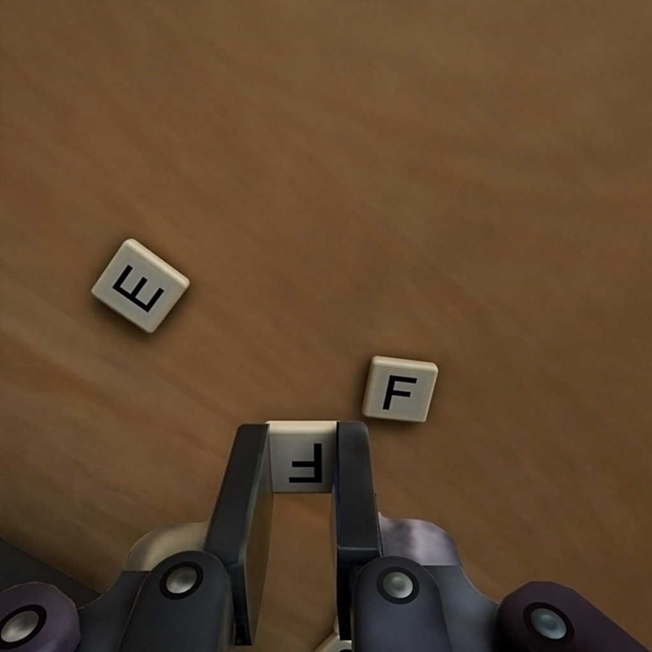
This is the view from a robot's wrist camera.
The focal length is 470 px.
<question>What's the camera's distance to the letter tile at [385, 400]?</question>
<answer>13.5cm</answer>
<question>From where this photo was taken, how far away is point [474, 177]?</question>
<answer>11.7cm</answer>
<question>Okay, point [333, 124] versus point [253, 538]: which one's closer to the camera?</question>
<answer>Point [253, 538]</answer>
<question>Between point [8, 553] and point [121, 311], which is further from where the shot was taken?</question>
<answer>Point [8, 553]</answer>
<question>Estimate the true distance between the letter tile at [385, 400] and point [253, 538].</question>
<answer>6.3cm</answer>
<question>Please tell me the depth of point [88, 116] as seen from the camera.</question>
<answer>11.1cm</answer>
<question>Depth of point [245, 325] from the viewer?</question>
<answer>13.1cm</answer>
